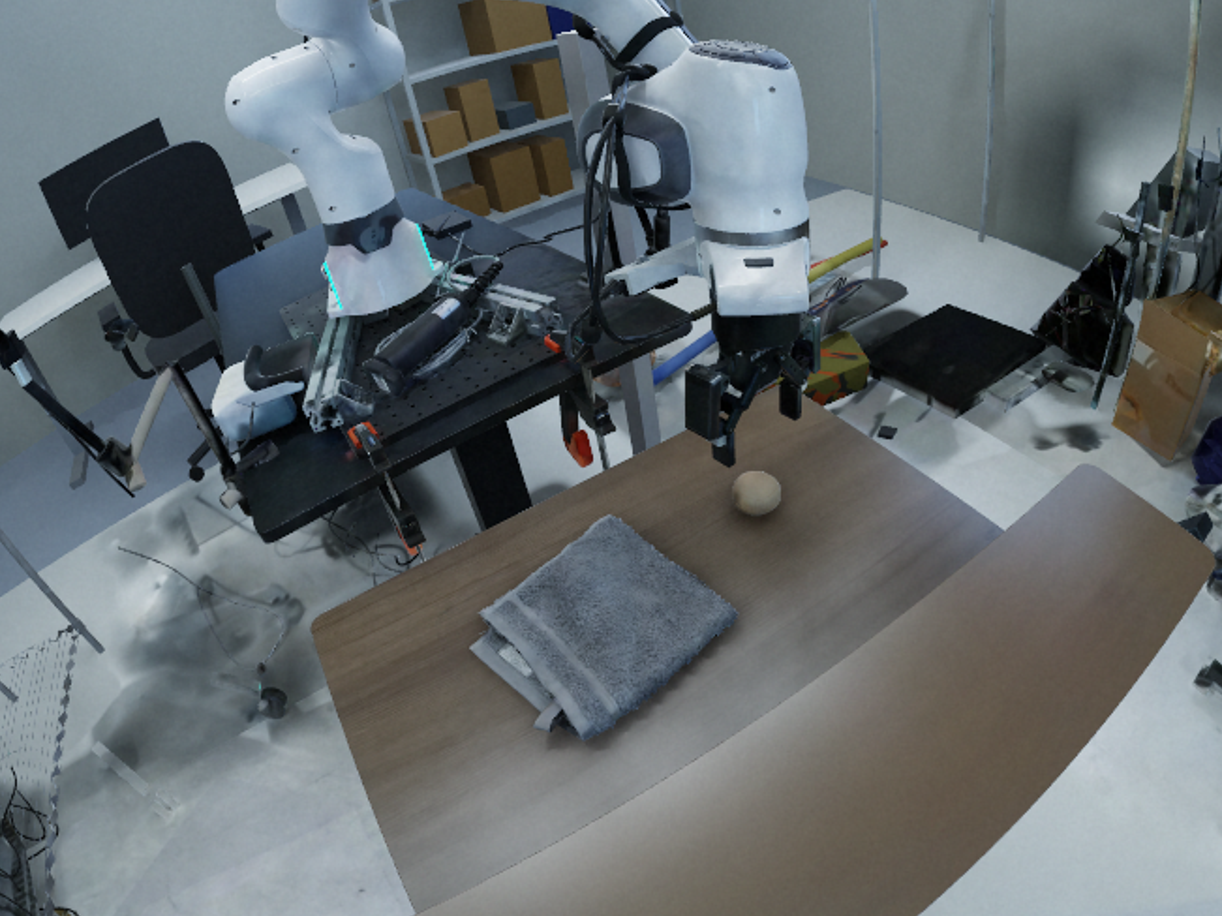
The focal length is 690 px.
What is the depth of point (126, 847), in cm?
120.8
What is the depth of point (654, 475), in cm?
74.8
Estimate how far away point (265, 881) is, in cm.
113.9
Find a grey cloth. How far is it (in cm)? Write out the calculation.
Location: (545, 631)
Endpoints: (519, 692), (676, 565)
Size in pixels = √((676 − 519)² + (692 − 565)²) = 202 px
True size ≈ 17.8 cm
Distance from the camera = focal length × true size ÷ size in pixels = 690 × 17.8 ÷ 202 = 60.8 cm
